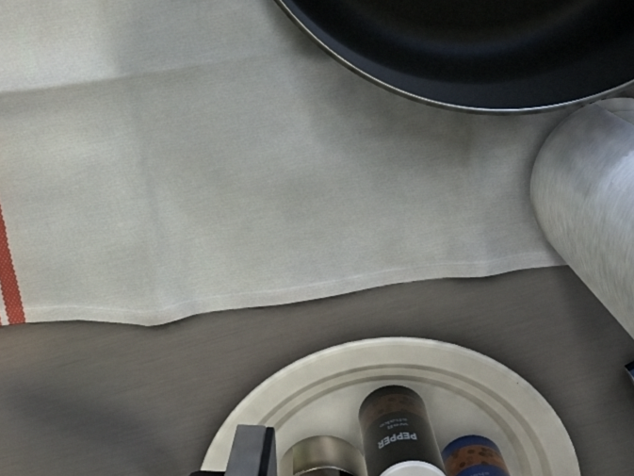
(1) what depth is the spot at column 490, row 198 at
Measure in inches. Reply in plain English.
Solution: 20.1 inches, roughly.
(2) Along the viewing direction, how far away is the spot at column 110, row 28 in inches? Reply in plain English.
Solution: Depth: 18.6 inches.
(3) Looking at this photo, what's the depth of the dark spice shaker @ column 401, row 422 in inches? Reply in plain English.
Solution: That's 19.5 inches.
(4) How far into the scene is the spot at column 567, row 333, counting from the camera in inches? Reply in plain English.
Solution: I'd say 21.2 inches.
